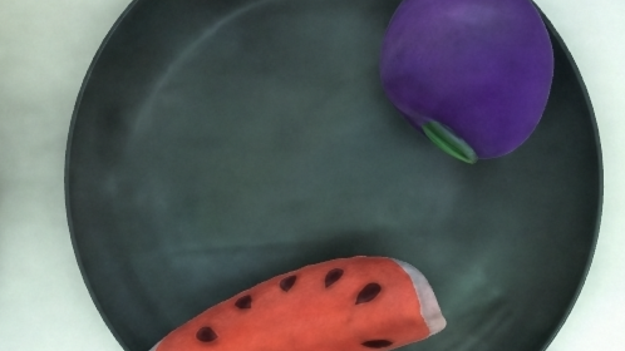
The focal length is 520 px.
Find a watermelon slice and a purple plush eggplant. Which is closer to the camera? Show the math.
Watermelon slice: at (290, 340), depth ≈ 22.2 cm
Purple plush eggplant: at (456, 53), depth ≈ 20.1 cm
Comparison: 20.1 < 22.2
Closer to the camera: purple plush eggplant
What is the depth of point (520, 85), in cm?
21.2
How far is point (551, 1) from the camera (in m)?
0.272
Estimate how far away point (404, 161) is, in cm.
26.9
